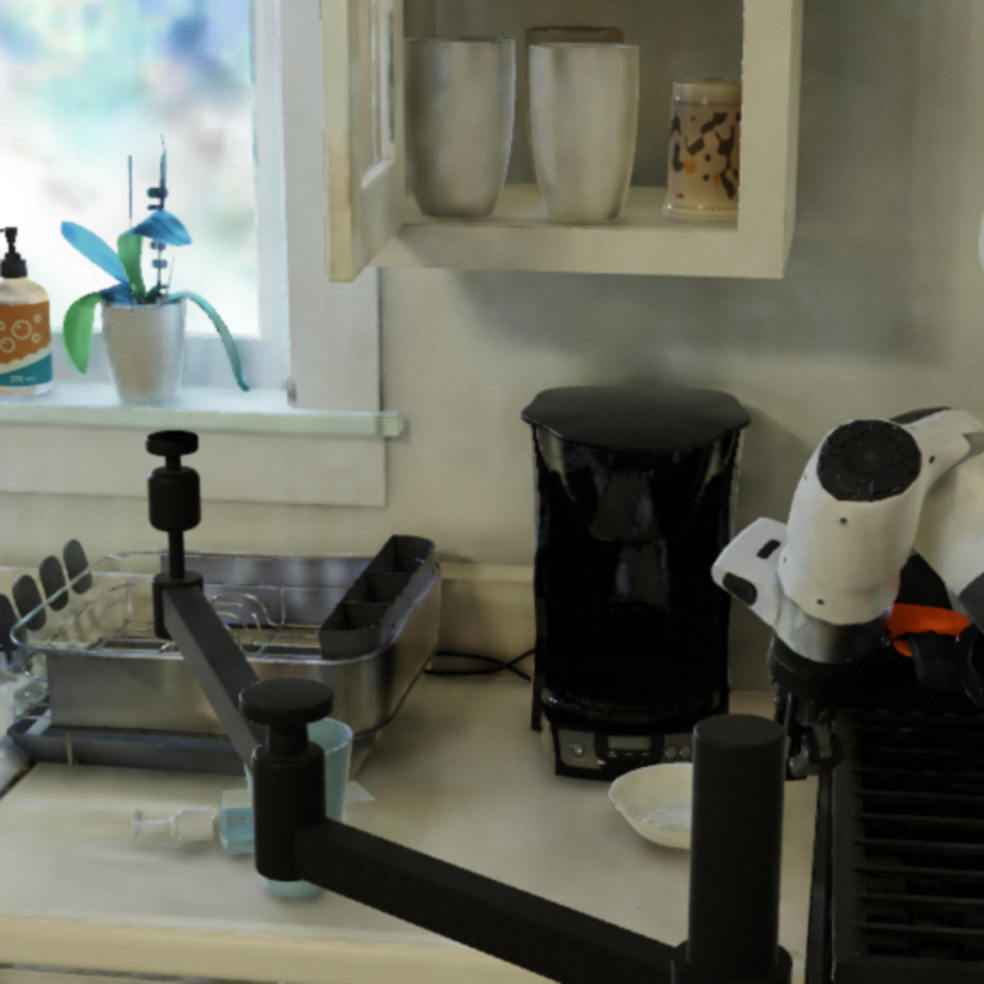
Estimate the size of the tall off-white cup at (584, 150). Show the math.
Physical span: about 15.1 cm
Edge pixels: (584, 43), (584, 221)
Apparent span = 221 - 43 = 178 px
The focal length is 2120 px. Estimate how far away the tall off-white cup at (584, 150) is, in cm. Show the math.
Depth = focal length * physical span / apparent span = 2120 * 15.1 / 178 = 179.8 cm
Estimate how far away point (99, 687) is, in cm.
190.2
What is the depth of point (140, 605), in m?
2.273
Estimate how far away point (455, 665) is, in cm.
220.0
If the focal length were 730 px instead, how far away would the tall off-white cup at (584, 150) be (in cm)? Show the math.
Depth = focal length * physical span / apparent span = 730 * 15.1 / 178 = 61.9 cm
